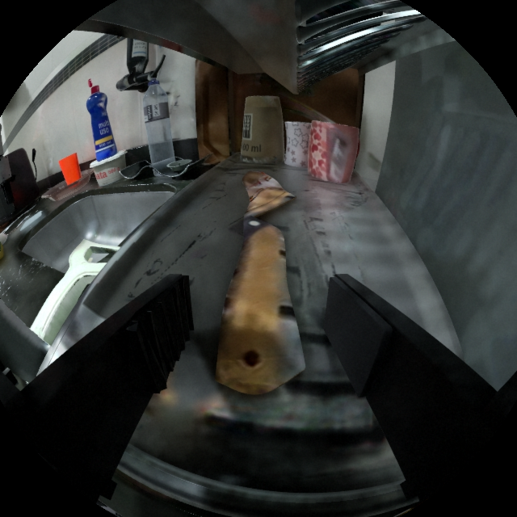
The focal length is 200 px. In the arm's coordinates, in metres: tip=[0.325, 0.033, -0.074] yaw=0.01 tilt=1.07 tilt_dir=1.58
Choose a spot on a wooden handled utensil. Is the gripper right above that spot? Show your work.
Wooden handled utensil: pixel (259, 315)
Going straight down, the gripper lands at: (258, 320)
Gap right in the image ≈ 0.000 m
Gap up in the image ≈ 0.003 m
Image right, in the arm's axes = (cos(yaw), sin(yaw)) = (cos(0.01), sin(0.01)) = (1.000, 0.010)
Image up, in the arm's axes = (-sin(yaw), cos(yaw)) = (-0.010, 1.000)
Move = gap right × image right + gap up × image up = 0.000 × (1.000, 0.010) + 0.003 × (-0.010, 1.000) = (0.000, 0.003) m
New position = tip + move = (0.325, 0.033) + (0.000, 0.003) = (0.325, 0.036) m
Length of the move = √(0.000² + 0.003²) = 0.003 m
Lined up (within 0.02 m)? 0.003 < 0.02, so yes
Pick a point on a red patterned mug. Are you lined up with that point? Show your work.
Red patterned mug: pixel (328, 159)
Going straight down, the gripper lands at: (258, 320)
Gap right in the image ≈ 0.100 m
Gap up in the image ≈ 0.231 m
Image right, in the arm's axes = (cos(yaw), sin(yaw)) = (cos(0.01), sin(0.01)) = (1.000, 0.010)
Image up, in the arm's axes = (-sin(yaw), cos(yaw)) = (-0.010, 1.000)
Move = gap right × image right + gap up × image up = 0.100 × (1.000, 0.010) + 0.231 × (-0.010, 1.000) = (0.098, 0.232) m
New position = tip + move = (0.325, 0.033) + (0.098, 0.232) = (0.423, 0.265) m
Length of the move = √(0.098² + 0.232²) = 0.252 m
Lined up (within 0.02 m)? 0.252 ≥ 0.02, so no
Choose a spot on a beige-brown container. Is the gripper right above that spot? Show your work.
Beige-brown container: pixel (259, 118)
Going straight down, the gripper lands at: (258, 320)
Gap right in the image ≈ 0.003 m
Gap up in the image ≈ 0.328 m
Image right, in the arm's axes = (cos(yaw), sin(yaw)) = (cos(0.01), sin(0.01)) = (1.000, 0.010)
Image up, in the arm's axes = (-sin(yaw), cos(yaw)) = (-0.010, 1.000)
Move = gap right × image right + gap up × image up = 0.003 × (1.000, 0.010) + 0.328 × (-0.010, 1.000) = (0.000, 0.328) m
New position = tip + move = (0.325, 0.033) + (0.000, 0.328) = (0.325, 0.361) m
Length of the move = √(0.000² + 0.328²) = 0.328 m
Lined up (within 0.02 m)? 0.328 ≥ 0.02, so no
